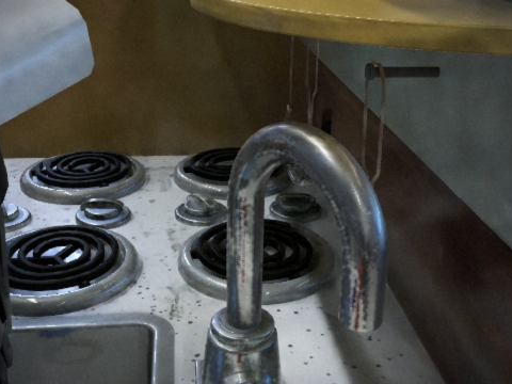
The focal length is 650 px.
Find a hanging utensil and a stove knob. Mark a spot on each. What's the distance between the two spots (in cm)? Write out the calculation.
Hanging utensil: pixel (309, 109), depth ≈ 56.2 cm
Stove knob: pixel (104, 207), depth ≈ 63.2 cm
Offset across the image ≈ 21.3 cm
Depth offset = 63.2 - 56.2 = 7.0 cm
Total distance = sqrt(offset across the image^2 + depth offset^2) = sqrt(21.3^2 + 7.0^2) = 22.4 cm
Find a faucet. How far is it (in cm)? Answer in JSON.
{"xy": [243, 209], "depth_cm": 31.7}
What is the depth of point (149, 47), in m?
0.758
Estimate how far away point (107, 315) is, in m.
0.485
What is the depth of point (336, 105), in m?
0.699
